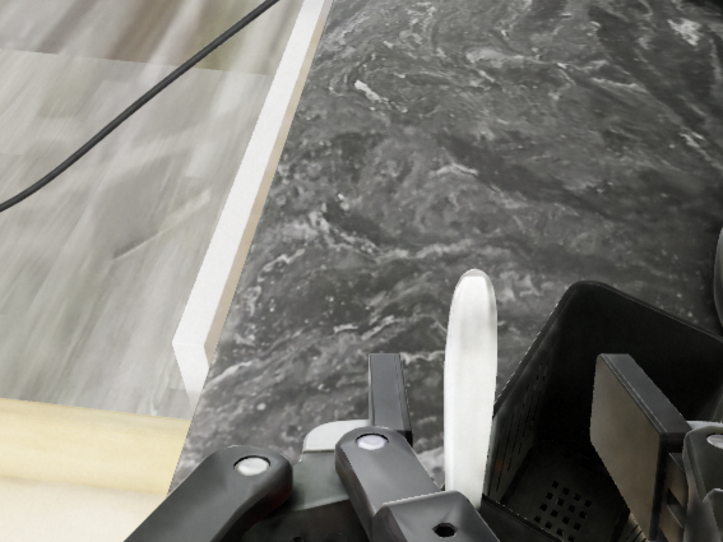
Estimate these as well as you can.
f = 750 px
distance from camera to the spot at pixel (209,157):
1.794 m.
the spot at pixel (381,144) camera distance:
0.483 m.
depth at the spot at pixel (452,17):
0.588 m.
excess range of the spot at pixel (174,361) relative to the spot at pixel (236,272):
0.919 m.
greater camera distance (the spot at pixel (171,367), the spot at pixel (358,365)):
The spot at pixel (171,367).
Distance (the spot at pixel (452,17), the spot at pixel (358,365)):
0.337 m.
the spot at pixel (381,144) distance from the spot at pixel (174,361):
1.026 m.
